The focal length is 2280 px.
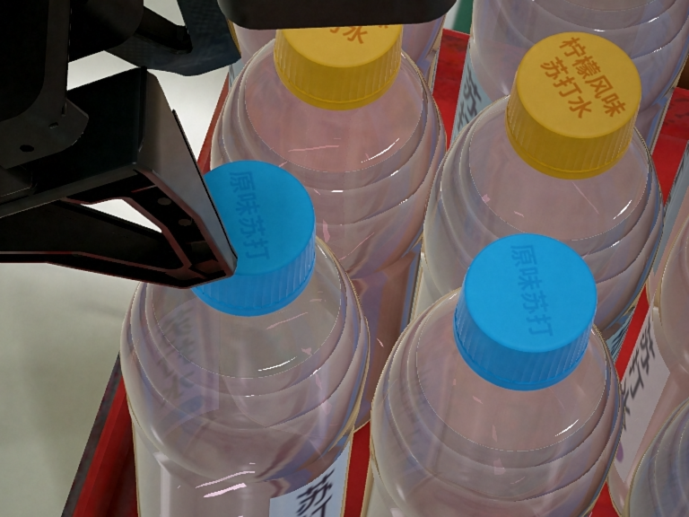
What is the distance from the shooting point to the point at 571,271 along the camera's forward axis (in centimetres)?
50.8

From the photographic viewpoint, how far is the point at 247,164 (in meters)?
0.517

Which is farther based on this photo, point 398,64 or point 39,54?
point 398,64

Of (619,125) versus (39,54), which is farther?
(619,125)

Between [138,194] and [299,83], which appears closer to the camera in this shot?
[138,194]

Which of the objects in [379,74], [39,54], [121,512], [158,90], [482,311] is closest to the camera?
[39,54]

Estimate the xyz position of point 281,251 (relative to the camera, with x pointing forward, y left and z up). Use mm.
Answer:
(507, 14, 2)

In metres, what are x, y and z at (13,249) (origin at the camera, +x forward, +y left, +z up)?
(0.441, 0.064, 0.002)

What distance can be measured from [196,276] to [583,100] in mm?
115

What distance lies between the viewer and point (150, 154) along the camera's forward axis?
0.398 metres

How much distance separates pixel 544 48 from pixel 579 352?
0.077m

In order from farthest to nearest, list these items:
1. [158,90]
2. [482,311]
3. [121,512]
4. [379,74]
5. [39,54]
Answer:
1. [121,512]
2. [379,74]
3. [482,311]
4. [158,90]
5. [39,54]

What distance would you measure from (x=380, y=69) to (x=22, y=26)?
6.84 inches

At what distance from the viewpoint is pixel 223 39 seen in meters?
0.489

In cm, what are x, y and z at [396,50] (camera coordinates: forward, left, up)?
(54.6, -1.2, 5.0)

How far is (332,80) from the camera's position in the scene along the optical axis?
1.780 ft

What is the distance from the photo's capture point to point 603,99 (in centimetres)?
53.7

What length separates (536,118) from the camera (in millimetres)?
534

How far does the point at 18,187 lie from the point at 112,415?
0.295 metres

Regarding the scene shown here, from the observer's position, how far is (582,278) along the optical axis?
0.507 metres

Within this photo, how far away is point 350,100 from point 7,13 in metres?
0.175

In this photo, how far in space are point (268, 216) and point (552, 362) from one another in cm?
7.1

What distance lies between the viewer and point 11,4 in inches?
15.23
